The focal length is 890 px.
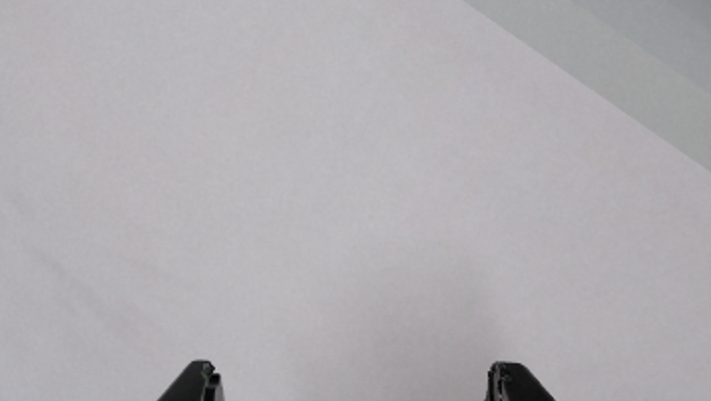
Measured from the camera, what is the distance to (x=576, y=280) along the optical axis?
27.9 cm

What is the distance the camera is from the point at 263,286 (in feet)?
1.100

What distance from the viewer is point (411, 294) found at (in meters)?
0.308

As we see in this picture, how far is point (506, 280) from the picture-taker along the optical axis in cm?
29.0

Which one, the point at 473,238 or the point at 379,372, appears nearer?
the point at 473,238

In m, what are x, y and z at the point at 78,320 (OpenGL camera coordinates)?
(-0.124, -0.053, -0.391)

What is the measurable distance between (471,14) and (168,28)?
0.109m

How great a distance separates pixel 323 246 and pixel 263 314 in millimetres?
45

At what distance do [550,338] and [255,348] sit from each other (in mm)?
118

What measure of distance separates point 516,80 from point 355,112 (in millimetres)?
54

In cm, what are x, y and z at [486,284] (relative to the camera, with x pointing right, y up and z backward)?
(4.2, -2.7, -29.3)

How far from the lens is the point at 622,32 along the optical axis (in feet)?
0.808

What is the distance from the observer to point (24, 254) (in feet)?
1.275

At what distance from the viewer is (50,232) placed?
14.76 inches

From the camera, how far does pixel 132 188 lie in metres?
0.343

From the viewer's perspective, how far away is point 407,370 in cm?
32.2

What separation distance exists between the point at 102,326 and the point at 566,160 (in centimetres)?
22.1

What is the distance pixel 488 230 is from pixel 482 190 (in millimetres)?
14

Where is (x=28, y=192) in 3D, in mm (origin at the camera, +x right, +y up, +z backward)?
(-139, 3, -370)
